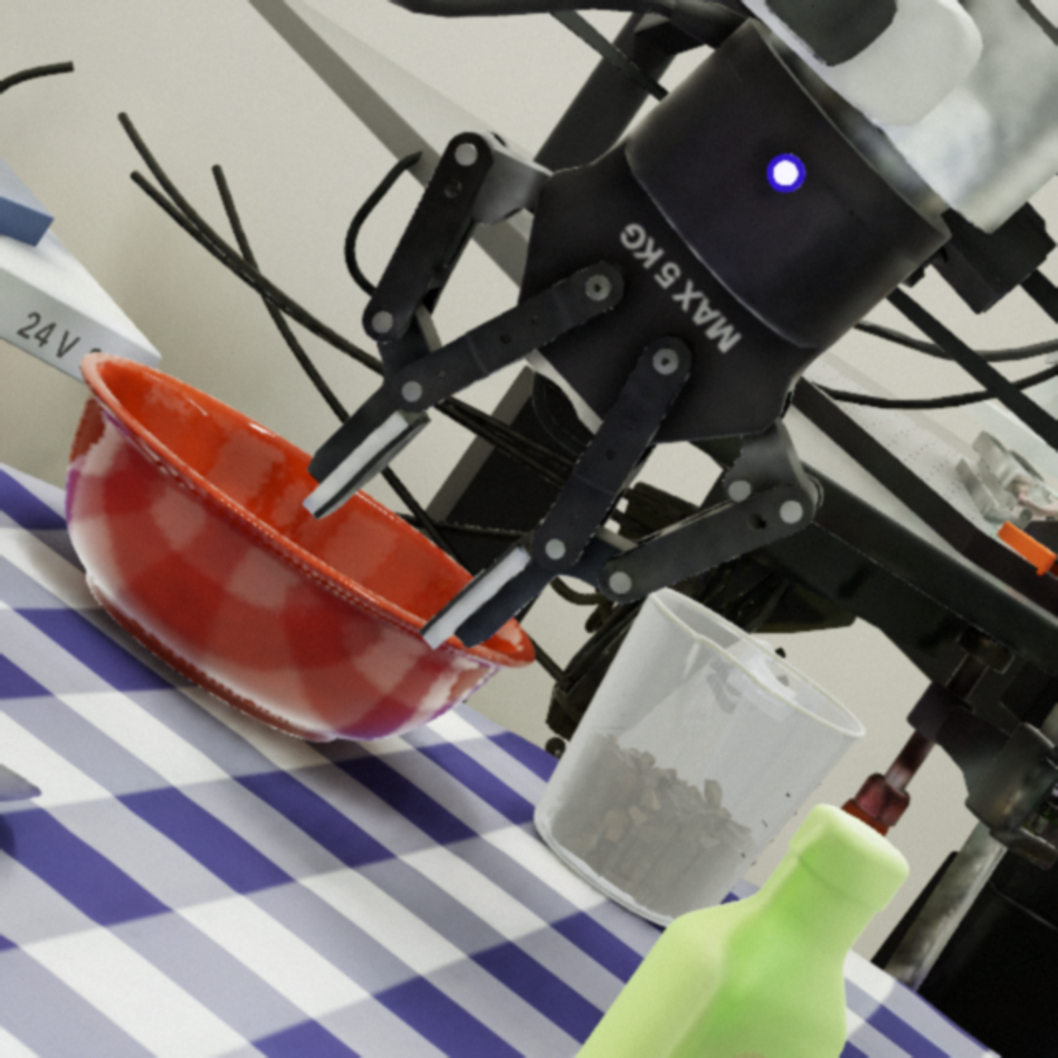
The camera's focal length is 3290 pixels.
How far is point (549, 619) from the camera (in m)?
2.53
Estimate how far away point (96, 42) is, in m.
2.18
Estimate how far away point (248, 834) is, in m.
0.86
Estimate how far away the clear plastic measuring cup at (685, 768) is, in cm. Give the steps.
Actual size ≈ 7.3 cm
Edges: (595, 695), (773, 840)
Apparent size = sqrt((773 - 595)^2 + (840 - 695)^2) = 230 px
Distance from the camera = focal length * actual size / apparent size = 3290 * 7.3 / 230 = 104.4 cm
